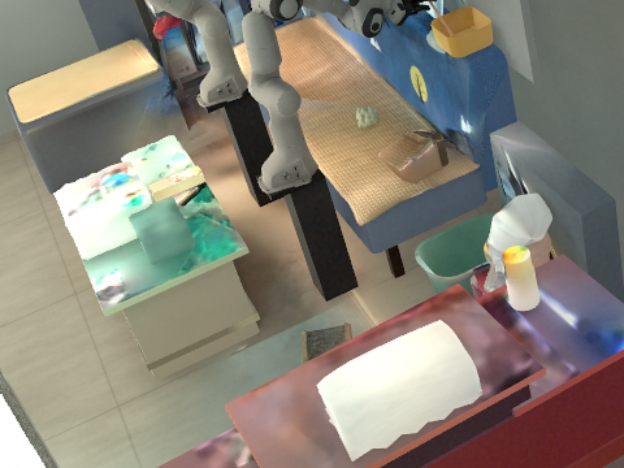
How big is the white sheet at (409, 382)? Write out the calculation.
Physical size ~ 39.9 cm
Opposite edges: (331, 422), (467, 354)
Apparent size = sqrt((467 - 331)**2 + (422 - 354)**2) = 152 px
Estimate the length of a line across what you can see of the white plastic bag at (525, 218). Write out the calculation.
Physical size ~ 23.8 cm
Opposite edges: (494, 247), (545, 202)
Apparent size = sqrt((545 - 494)**2 + (247 - 202)**2) = 68 px
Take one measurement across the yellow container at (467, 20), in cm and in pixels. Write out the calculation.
Physical size ~ 21.0 cm
Opposite edges: (437, 42), (491, 20)
Apparent size = sqrt((491 - 437)**2 + (42 - 20)**2) = 58 px
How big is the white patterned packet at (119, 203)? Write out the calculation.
Physical size ~ 31.7 cm
Opposite edges: (66, 226), (148, 191)
Apparent size = sqrt((148 - 66)**2 + (226 - 191)**2) = 89 px
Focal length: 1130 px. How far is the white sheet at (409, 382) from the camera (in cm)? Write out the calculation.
Distance = focal length * physical size / apparent size = 1130 * 39.9 / 152 = 296.6 cm
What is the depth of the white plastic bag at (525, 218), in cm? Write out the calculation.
Distance = focal length * physical size / apparent size = 1130 * 23.8 / 68 = 395.5 cm
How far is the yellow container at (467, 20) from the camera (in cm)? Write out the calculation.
Distance = focal length * physical size / apparent size = 1130 * 21.0 / 58 = 409.1 cm
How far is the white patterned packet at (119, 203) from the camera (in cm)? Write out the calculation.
Distance = focal length * physical size / apparent size = 1130 * 31.7 / 89 = 402.5 cm
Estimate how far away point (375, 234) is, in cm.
414.9
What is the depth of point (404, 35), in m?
4.476
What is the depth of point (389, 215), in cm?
413.3
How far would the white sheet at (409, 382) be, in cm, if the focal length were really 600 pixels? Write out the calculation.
Distance = focal length * physical size / apparent size = 600 * 39.9 / 152 = 157.5 cm
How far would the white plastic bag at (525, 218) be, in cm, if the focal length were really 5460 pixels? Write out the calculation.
Distance = focal length * physical size / apparent size = 5460 * 23.8 / 68 = 1911.0 cm
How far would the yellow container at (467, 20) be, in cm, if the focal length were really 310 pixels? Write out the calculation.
Distance = focal length * physical size / apparent size = 310 * 21.0 / 58 = 112.2 cm
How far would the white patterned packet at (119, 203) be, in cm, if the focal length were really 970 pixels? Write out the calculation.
Distance = focal length * physical size / apparent size = 970 * 31.7 / 89 = 345.5 cm
